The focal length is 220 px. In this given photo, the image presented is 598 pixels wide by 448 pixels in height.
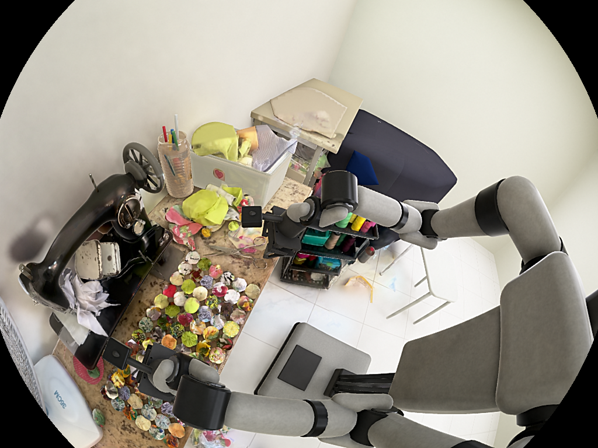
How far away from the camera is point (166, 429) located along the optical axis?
247mm

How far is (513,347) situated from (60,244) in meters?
0.670

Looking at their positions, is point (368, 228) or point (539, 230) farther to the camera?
point (368, 228)

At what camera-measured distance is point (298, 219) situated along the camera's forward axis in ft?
1.362

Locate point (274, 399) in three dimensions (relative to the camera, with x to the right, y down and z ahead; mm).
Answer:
(-33, 232, 223)

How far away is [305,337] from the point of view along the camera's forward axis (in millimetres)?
998

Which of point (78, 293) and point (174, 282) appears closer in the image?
point (78, 293)

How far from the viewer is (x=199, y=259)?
0.506m

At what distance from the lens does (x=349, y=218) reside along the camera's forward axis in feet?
2.951

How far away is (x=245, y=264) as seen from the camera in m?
0.538

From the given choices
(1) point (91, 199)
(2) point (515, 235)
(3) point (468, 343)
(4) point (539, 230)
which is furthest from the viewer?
(1) point (91, 199)

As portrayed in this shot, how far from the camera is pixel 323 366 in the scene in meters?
0.921

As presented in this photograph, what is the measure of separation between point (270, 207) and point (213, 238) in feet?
0.669

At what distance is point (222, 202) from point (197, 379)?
1.508ft

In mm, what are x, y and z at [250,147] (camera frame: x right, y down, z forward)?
(-137, -217, 586)

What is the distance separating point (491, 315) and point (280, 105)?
1.092 metres

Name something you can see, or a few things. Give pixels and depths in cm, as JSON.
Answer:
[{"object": "multicoloured fabric yo-yo patchwork", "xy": [239, 319], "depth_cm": 44.6}, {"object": "crumpled white cloth", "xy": [90, 300], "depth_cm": 26.9}, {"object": "black sewing machine", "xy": [109, 204], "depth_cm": 29.0}]

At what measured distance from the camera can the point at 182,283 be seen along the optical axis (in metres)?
0.456
